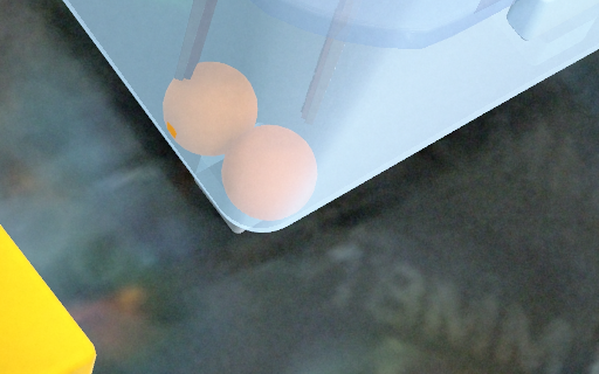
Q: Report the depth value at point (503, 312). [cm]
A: 101.7cm
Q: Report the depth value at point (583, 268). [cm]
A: 103.6cm
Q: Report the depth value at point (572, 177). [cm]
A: 105.9cm
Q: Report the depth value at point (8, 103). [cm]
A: 102.2cm
